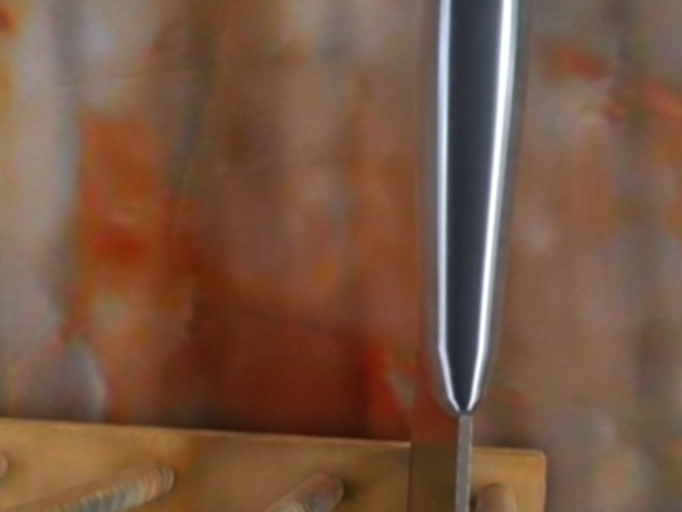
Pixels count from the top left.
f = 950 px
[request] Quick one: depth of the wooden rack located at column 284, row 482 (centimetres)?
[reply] I'd say 24.5 cm.
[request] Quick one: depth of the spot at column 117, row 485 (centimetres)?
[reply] I'd say 21.7 cm.
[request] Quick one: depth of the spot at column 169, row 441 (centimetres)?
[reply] I'd say 25.1 cm.
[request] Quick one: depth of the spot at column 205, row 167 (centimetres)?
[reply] I'd say 27.4 cm.
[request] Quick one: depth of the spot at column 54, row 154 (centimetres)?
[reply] I'd say 28.2 cm.
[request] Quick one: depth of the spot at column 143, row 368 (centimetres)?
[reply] I'd say 27.1 cm.
